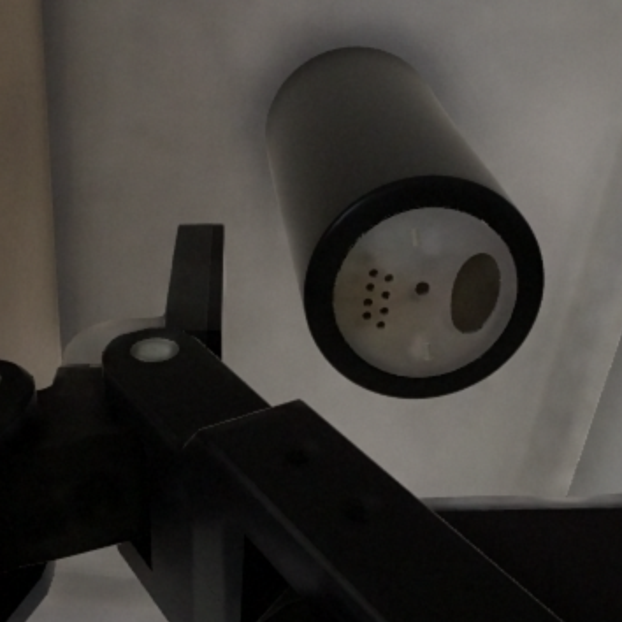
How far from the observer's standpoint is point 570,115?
24.4 centimetres

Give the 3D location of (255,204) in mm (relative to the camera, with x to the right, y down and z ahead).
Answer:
(-13, -25, 249)

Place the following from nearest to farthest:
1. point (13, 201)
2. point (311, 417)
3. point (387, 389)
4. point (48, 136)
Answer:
point (311, 417) → point (387, 389) → point (13, 201) → point (48, 136)

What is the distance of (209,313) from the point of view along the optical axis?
12.7cm

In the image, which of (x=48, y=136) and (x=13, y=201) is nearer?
(x=13, y=201)

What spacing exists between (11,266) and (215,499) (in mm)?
123

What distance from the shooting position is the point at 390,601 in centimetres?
7.4

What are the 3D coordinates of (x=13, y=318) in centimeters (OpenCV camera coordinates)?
(-5.9, 0.2, 20.6)

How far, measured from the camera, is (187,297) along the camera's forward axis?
13.1 cm

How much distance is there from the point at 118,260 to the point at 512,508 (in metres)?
0.173

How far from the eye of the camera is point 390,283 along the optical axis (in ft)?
0.522

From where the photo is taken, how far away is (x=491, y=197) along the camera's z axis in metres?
0.154

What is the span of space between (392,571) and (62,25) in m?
0.182

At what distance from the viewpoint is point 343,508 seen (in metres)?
0.084

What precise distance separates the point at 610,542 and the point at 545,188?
171 mm

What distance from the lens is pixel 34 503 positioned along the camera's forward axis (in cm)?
10.9

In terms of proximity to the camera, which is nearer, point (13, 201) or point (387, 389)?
point (387, 389)

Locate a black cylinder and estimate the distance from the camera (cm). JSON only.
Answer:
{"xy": [403, 252], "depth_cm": 15.7}
